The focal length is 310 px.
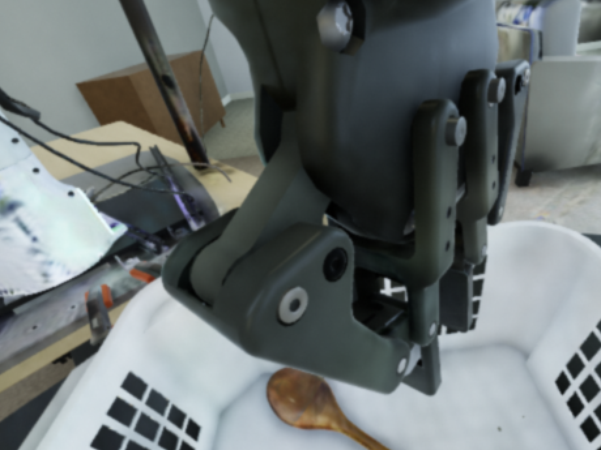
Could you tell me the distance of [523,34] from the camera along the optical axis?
4.495ft

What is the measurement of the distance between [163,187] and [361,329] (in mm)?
657

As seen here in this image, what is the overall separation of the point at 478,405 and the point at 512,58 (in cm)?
188.3

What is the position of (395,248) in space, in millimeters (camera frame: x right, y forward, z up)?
(26, 81, -7)

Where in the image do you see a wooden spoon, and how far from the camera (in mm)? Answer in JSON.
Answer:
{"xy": [308, 399], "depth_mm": 230}

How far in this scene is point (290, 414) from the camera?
22.2cm

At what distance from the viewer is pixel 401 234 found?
0.07 m

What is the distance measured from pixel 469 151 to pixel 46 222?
495 millimetres

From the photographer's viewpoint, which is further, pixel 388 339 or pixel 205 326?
pixel 205 326

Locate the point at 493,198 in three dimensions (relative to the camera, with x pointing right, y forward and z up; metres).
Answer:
(0.061, 0.091, 0.008)

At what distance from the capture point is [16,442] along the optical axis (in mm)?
273

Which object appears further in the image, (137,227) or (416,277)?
(137,227)

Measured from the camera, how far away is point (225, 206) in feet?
1.97

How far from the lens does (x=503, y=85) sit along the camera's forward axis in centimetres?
7.2

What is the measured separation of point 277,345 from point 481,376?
24.5 cm

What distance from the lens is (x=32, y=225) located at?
42.1 centimetres

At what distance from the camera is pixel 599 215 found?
4.423ft

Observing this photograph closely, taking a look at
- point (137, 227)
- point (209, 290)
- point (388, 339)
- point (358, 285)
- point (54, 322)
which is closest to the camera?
point (209, 290)
